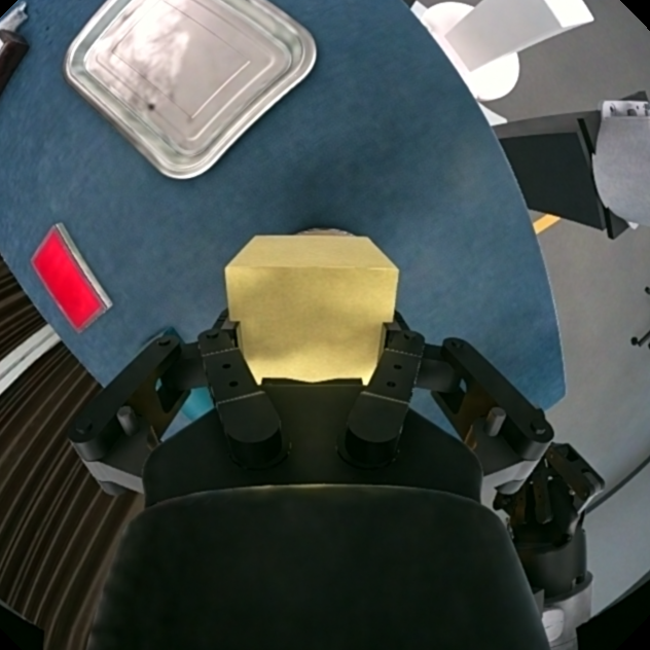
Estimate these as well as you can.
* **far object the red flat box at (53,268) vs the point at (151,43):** The red flat box at (53,268).
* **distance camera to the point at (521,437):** 6.7 cm.
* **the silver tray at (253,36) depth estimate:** 18.5 cm.
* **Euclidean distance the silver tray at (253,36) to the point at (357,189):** 18.7 cm.
